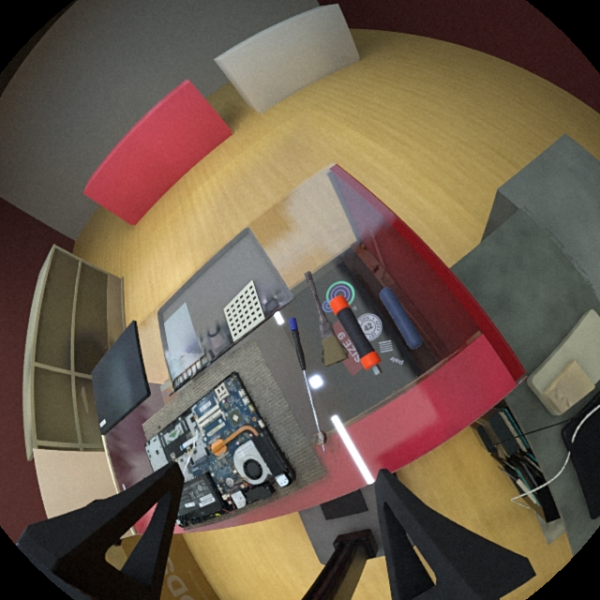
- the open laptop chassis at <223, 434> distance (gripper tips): 42.0cm
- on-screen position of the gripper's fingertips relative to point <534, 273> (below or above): below
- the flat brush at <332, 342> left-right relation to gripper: right
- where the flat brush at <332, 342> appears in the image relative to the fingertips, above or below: above
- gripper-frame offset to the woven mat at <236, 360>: left: 11.7cm / down: 14.0cm / forward: 38.3cm
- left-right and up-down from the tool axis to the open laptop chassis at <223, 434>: left: 13.9cm / down: 26.4cm
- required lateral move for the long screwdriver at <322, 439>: right
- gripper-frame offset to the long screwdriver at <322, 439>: right: 4.7cm / down: 20.8cm / forward: 23.6cm
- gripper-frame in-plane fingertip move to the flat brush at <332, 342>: right: 6.4cm / down: 7.3cm
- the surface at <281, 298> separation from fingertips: 41.8cm
